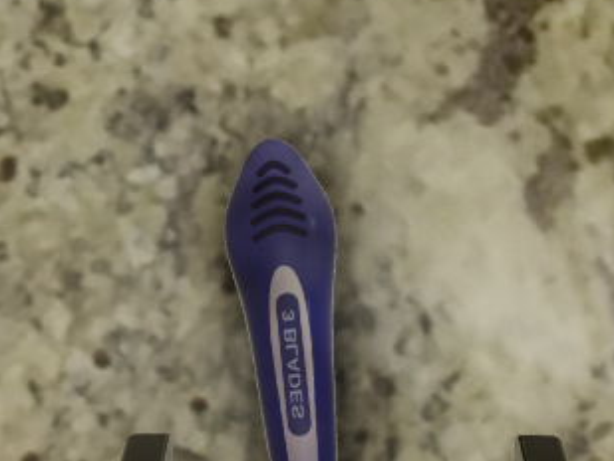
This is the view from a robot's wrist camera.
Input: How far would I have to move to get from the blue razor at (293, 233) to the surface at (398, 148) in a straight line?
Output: ~3.0 centimeters
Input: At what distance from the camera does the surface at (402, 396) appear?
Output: ~27.2 centimeters
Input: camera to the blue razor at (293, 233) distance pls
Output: ~25.8 centimeters
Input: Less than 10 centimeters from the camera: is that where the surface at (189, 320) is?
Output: No
